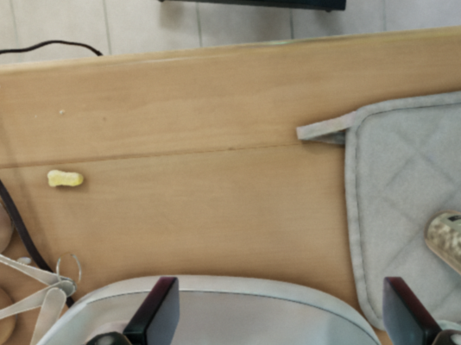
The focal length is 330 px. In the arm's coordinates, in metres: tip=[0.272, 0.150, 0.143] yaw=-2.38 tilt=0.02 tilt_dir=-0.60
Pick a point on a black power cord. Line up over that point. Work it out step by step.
Black power cord: at (28, 239)
Spot straight below the gripper: (277, 204)
Error right in the picture ≈ -0.209 m
Error up in the picture ≈ -0.027 m
Picture right, in the arm's axes = (cos(yaw), sin(yaw)) = (cos(-2.38), sin(-2.38)) = (-0.724, -0.690)
Picture up, in the arm's axes = (-sin(yaw), cos(yaw)) = (0.690, -0.724)
Move = error right · picture right + error up · picture up = -0.209 · (-0.724, -0.690) + (-0.027) · (0.690, -0.724) = (0.133, 0.164) m
Target = tip + move = (0.272, 0.150) + (0.133, 0.164) = (0.405, 0.314) m
Length of the move = √(0.133² + 0.164²) = 0.211 m
Lined up before the move (within 0.02 m)? 0.211 ≥ 0.02, so no
